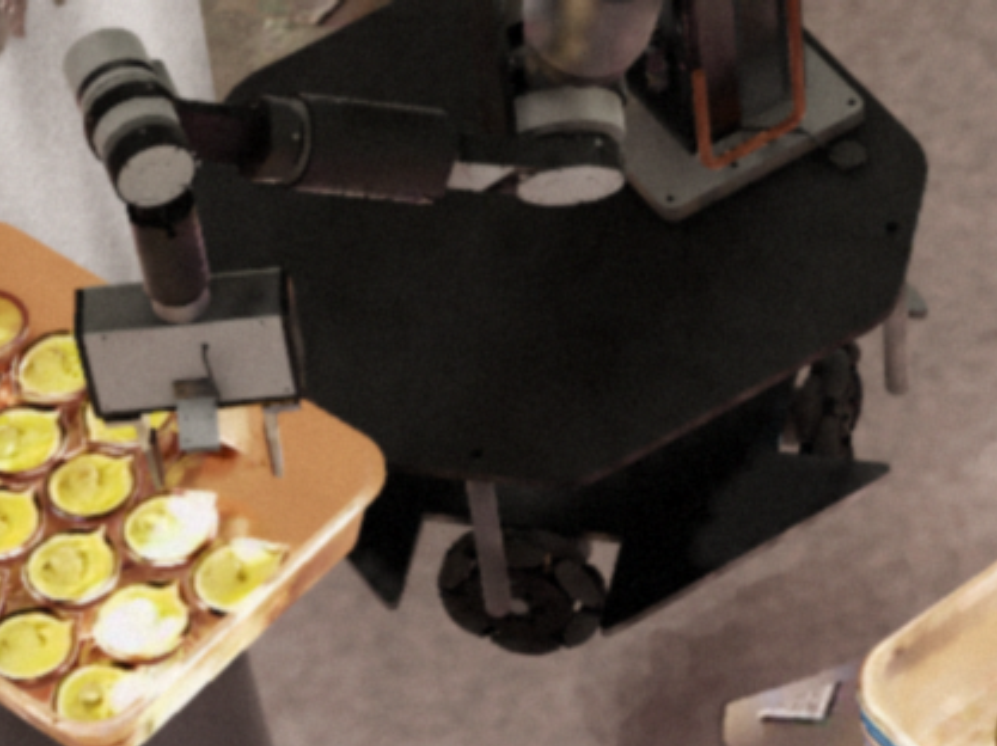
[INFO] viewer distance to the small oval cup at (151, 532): 3.25 meters
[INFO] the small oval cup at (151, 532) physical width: 0.07 meters
